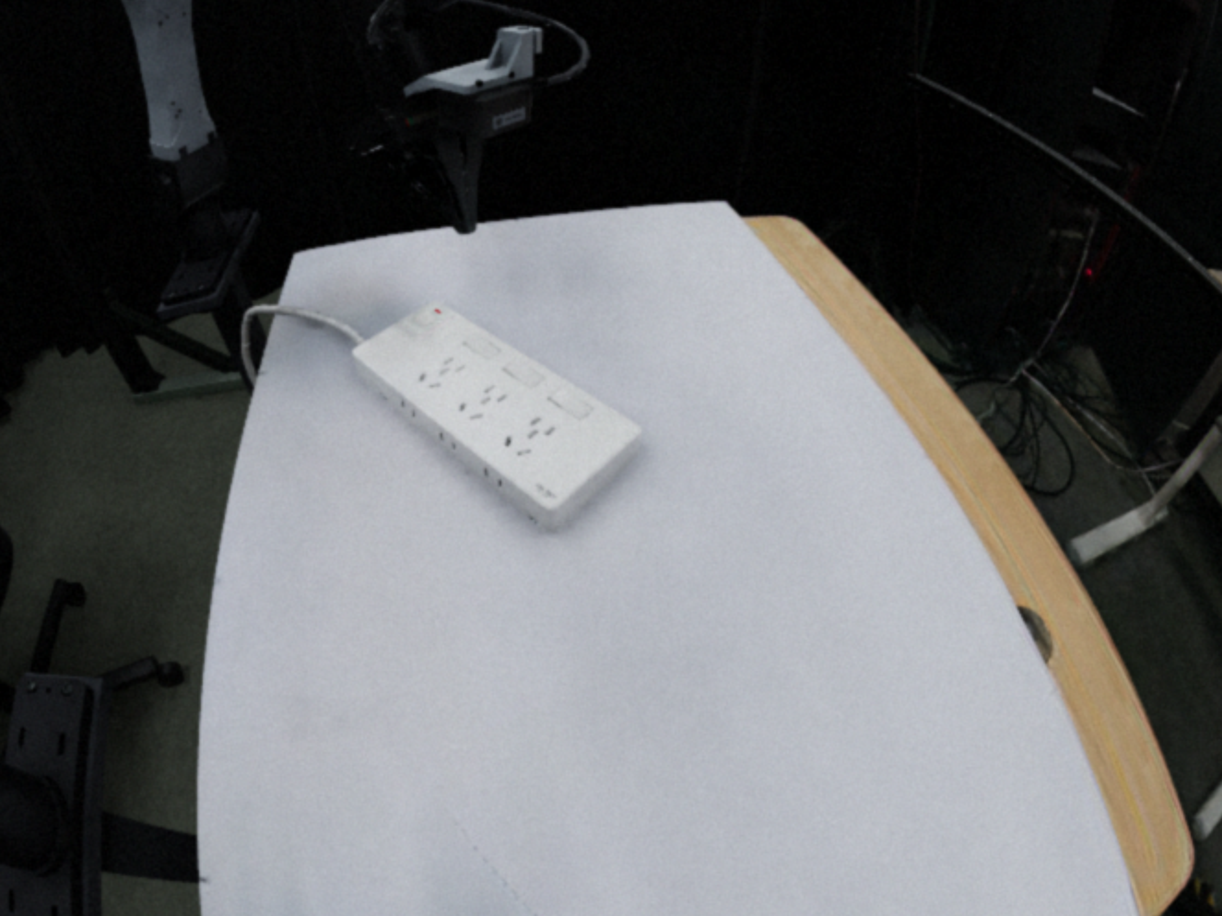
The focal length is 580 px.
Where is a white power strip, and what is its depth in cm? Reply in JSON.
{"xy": [467, 413], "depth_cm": 38.0}
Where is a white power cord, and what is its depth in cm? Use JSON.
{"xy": [354, 336], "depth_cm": 45.6}
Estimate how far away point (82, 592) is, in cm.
95.6
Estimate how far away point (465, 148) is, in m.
0.35
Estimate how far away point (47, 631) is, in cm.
79.5
